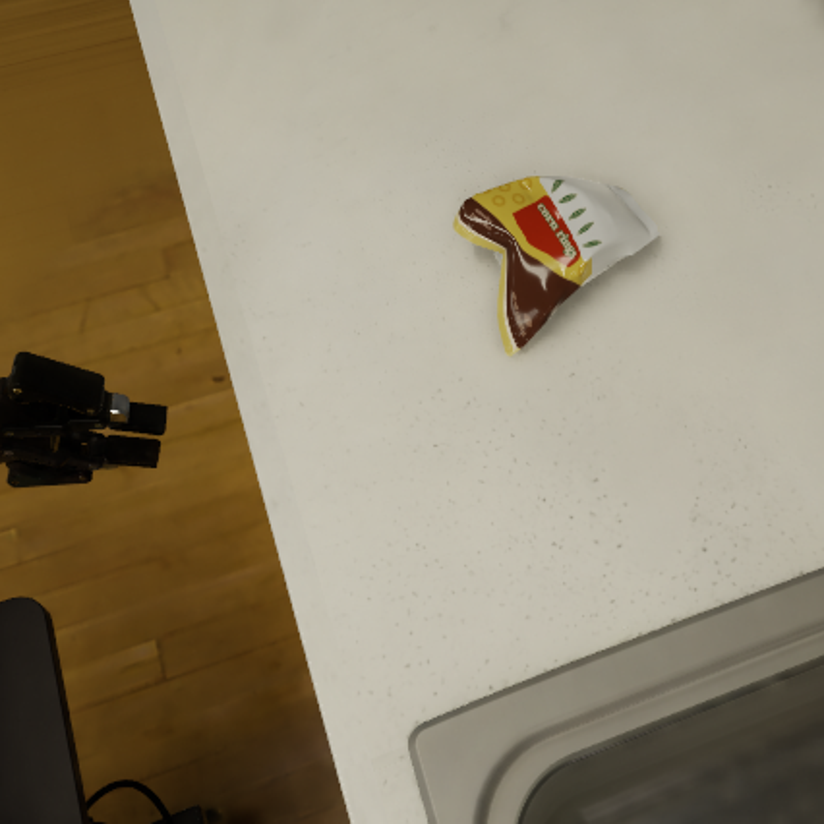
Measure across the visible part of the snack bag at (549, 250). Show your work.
Physical size ≈ 9.6 cm
Edges: (497, 186), (580, 287)
Size in the image = √((580 - 497)² + (287 - 186)²) = 131 px
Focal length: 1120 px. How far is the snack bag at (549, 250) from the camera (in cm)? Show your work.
Distance from the camera = focal length × physical size / size in the image = 1120 × 9.6 / 131 = 82.1 cm
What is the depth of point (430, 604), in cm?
69.5
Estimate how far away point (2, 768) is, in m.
0.698
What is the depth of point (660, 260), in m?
0.831
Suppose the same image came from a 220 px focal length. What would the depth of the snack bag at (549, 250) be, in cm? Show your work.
Distance from the camera = focal length × physical size / size in the image = 220 × 9.6 / 131 = 16.1 cm
